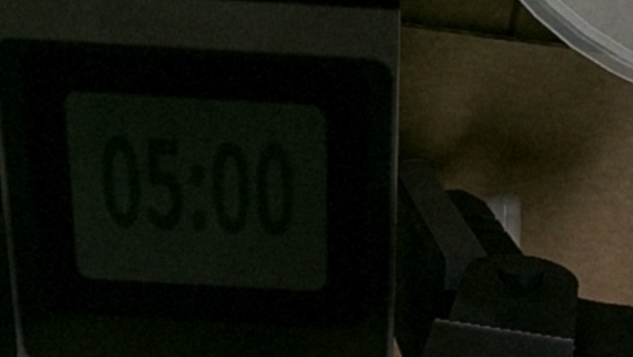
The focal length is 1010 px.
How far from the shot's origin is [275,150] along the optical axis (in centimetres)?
13.6

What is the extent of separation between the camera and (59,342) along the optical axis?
14.2cm

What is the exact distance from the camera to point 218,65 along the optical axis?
13.1 cm

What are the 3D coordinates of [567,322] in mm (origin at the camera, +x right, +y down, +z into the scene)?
(25, 14, 106)

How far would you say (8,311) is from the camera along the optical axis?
0.14 m

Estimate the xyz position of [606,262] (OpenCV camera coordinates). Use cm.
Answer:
(4.9, 1.4, 18.2)

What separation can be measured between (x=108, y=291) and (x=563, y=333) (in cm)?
6.4

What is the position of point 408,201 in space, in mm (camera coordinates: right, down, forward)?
(12, 3, 138)

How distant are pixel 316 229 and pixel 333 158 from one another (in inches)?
0.41

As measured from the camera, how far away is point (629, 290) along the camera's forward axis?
183 millimetres

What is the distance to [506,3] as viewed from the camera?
17.6 cm

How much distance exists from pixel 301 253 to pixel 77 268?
0.03 m

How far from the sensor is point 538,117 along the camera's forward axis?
0.17 m

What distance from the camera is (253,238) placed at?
0.14 meters

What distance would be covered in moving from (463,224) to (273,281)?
0.092 feet

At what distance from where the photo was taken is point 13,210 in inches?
5.29
